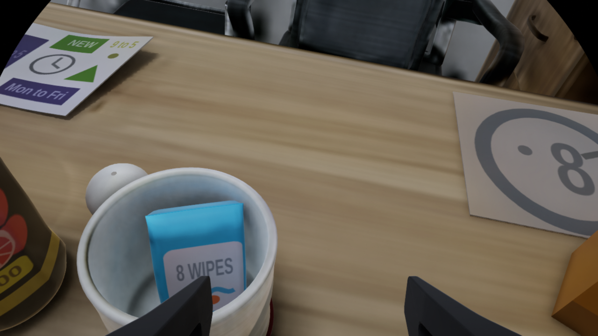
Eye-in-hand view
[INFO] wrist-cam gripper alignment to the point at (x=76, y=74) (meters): left by 0.226 and up by 0.018
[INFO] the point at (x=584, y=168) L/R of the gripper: right
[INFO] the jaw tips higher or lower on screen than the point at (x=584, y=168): lower
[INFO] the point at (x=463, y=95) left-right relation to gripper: right
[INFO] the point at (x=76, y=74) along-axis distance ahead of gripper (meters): 0.307
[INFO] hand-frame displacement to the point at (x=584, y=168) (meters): right by 0.276, down by 0.066 and forward by 0.263
